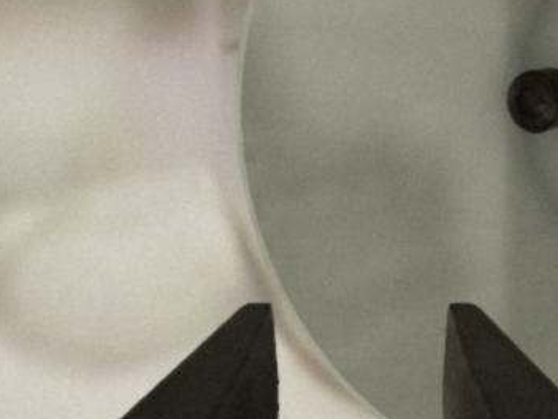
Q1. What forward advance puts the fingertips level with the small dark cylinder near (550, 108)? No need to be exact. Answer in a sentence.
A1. The forward distance from the fingertips along the gripper's pointing direction to the small dark cylinder near (550, 108) is 13 centimeters.

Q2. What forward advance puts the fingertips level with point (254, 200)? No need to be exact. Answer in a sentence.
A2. The forward distance from the fingertips along the gripper's pointing direction to point (254, 200) is 8 centimeters.

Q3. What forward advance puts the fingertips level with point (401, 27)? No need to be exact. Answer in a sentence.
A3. The forward distance from the fingertips along the gripper's pointing direction to point (401, 27) is 12 centimeters.

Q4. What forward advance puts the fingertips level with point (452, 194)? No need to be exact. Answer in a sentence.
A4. The forward distance from the fingertips along the gripper's pointing direction to point (452, 194) is 11 centimeters.

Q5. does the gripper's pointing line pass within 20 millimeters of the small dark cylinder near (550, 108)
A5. No

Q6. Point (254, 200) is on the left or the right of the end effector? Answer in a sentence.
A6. Point (254, 200) is positioned to the gripper's left.

